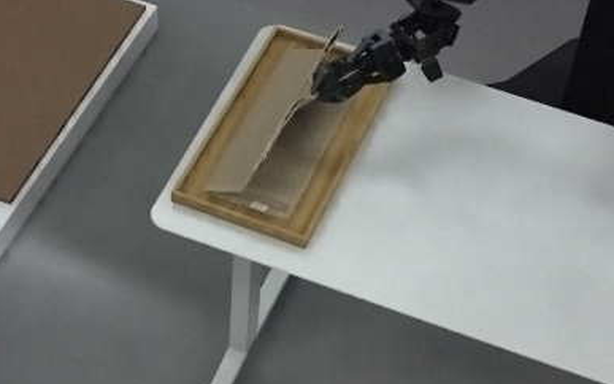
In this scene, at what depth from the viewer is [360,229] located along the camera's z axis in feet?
8.79

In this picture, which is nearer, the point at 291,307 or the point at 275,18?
the point at 291,307

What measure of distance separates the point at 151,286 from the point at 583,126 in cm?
116.3

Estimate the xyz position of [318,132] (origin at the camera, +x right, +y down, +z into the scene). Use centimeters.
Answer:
(2.1, -11.1, 280.2)

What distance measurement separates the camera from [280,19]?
13.604 ft

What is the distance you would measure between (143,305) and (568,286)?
121.8cm

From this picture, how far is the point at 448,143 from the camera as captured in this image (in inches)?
111.45

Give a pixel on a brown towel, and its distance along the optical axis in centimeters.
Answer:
[260, 175], 272.6 centimeters

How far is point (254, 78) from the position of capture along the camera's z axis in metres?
2.90

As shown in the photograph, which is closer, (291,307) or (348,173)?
(348,173)

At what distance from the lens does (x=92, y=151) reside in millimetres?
3797

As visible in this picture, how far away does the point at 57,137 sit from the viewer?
3.70 m

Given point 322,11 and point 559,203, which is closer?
point 559,203

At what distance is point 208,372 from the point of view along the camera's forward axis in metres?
3.40

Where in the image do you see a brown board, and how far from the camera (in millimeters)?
(13, 37), 3886 millimeters

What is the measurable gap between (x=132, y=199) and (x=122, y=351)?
17.72 inches

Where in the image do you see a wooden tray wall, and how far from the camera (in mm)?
(330, 192), 2698 mm

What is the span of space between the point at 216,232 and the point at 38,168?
1.10m

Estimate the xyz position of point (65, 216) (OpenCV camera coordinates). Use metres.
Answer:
(-0.586, 0.060, 3.657)

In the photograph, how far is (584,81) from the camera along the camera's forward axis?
3.42 meters
